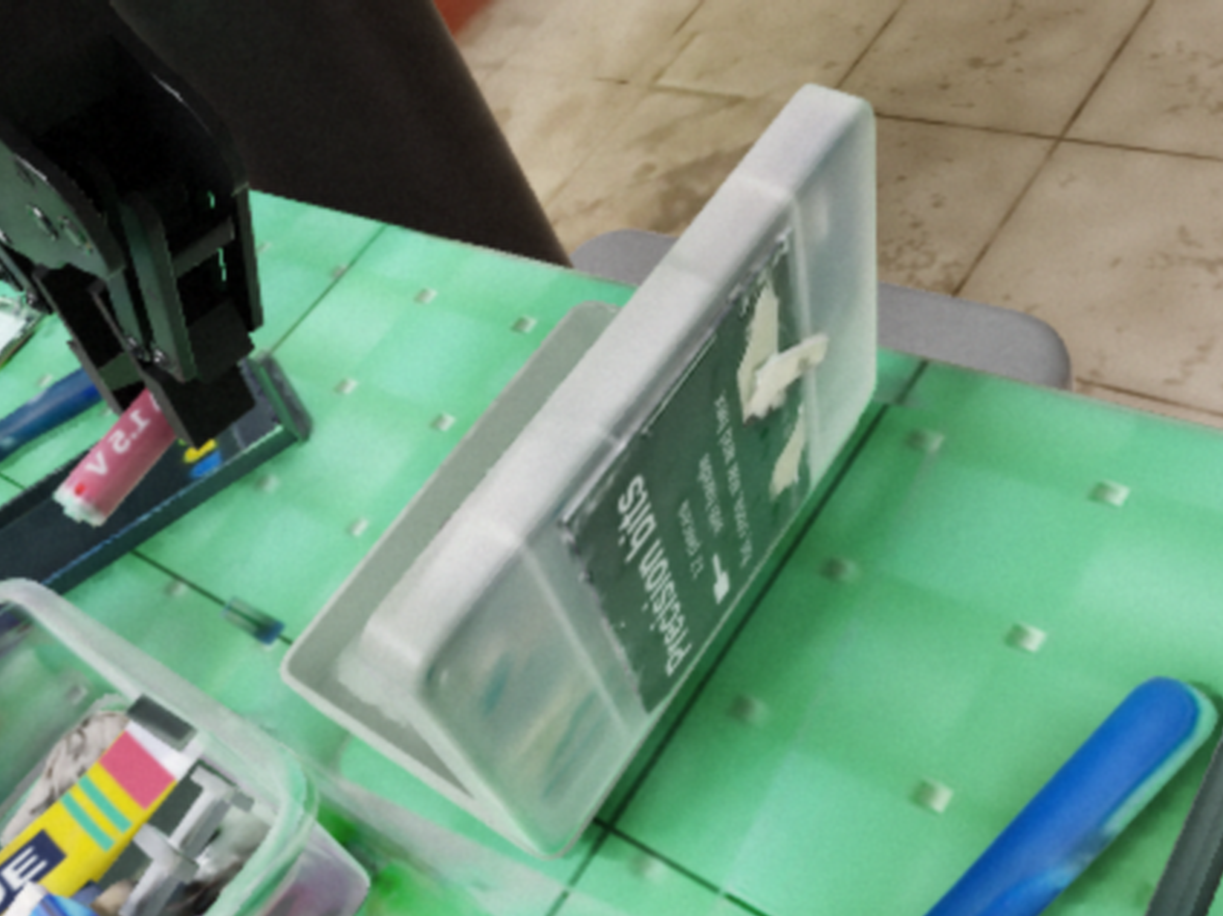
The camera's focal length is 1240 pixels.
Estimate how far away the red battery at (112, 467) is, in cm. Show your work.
True span ≈ 2.6 cm
Edges: (70, 516), (161, 412)
Span in the image = √((161 - 70)² + (516 - 412)²) = 138 px
Depth = focal length · true span / span in the image = 1240 · 2.6 / 138 = 23.4 cm
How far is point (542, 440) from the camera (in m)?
0.173
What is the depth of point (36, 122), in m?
0.171
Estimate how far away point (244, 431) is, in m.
0.347
